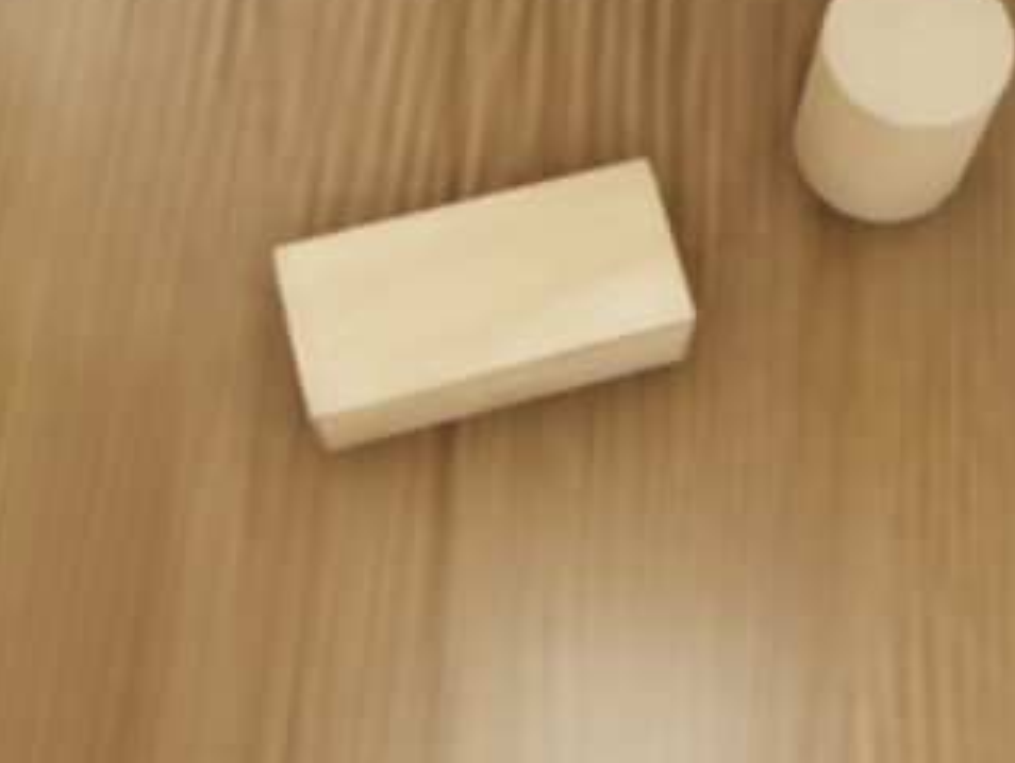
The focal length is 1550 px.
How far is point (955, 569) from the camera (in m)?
0.236
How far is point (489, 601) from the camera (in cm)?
23.6
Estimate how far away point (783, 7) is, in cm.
26.8
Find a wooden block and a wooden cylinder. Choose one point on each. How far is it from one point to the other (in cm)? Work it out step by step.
Wooden block: pixel (473, 320), depth ≈ 23.5 cm
Wooden cylinder: pixel (882, 78), depth ≈ 22.9 cm
Gap in the image plane ≈ 7.0 cm
Depth gap = 23.5 − 22.9 = 0.6 cm
Straight-line distance = √(gap in the image plane² + depth gap²) = √(7.0² + 0.6²) = 7.0 cm
